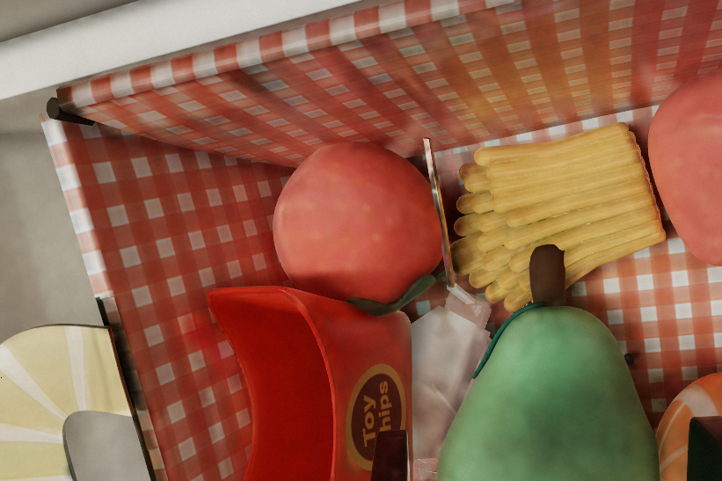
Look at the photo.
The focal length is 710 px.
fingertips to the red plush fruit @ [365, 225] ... 7.7 centimetres.
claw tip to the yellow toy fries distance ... 8.2 centimetres.
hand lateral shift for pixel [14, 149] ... Left 16.0 centimetres.
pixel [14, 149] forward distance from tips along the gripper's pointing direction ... 8.4 centimetres.
